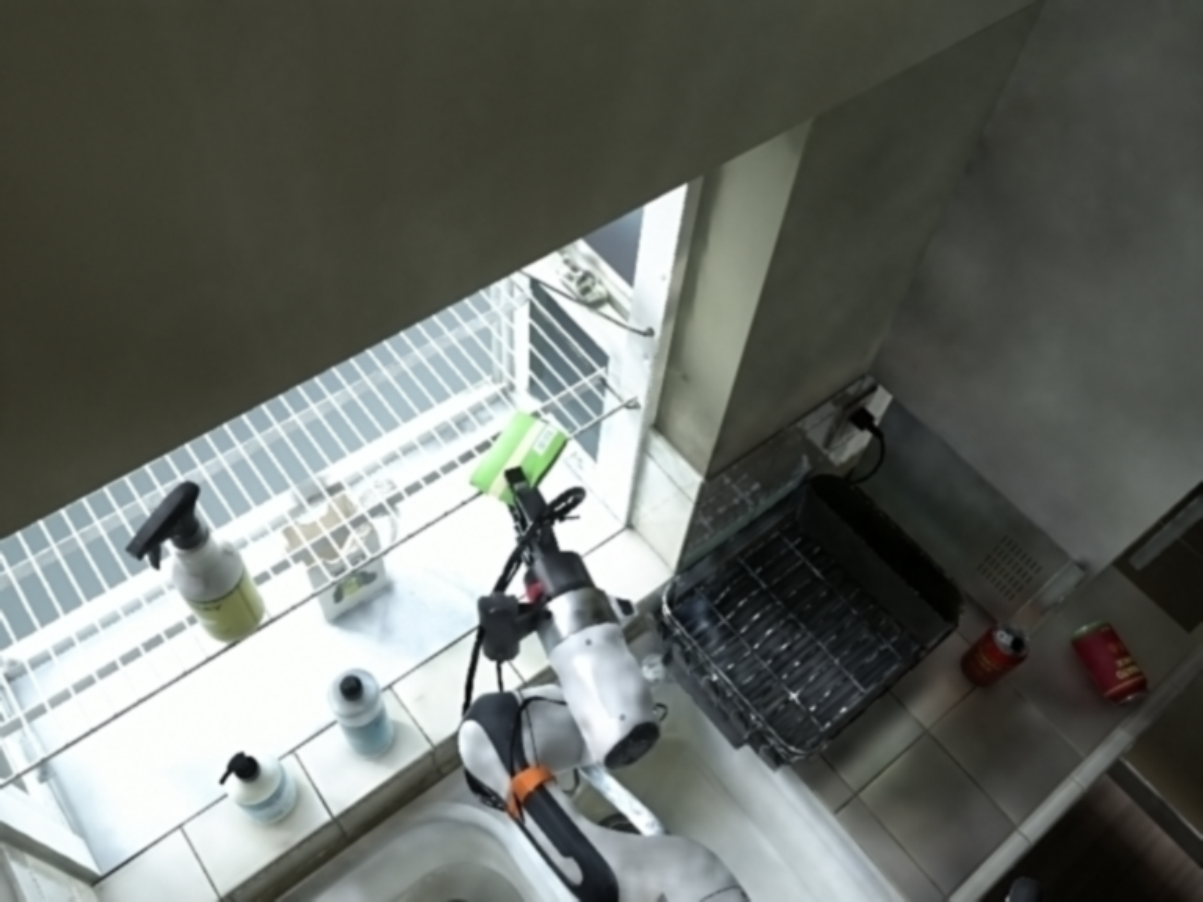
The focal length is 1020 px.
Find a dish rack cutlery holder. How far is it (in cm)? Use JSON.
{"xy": [901, 583], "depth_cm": 150.9}
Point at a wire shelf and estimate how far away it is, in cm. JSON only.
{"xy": [36, 713], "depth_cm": 106.6}
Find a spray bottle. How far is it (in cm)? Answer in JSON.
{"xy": [213, 570], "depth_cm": 99.5}
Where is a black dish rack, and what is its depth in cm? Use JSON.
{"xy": [766, 517], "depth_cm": 160.7}
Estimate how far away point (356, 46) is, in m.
0.500
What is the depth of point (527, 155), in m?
0.640
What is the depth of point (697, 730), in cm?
164.3
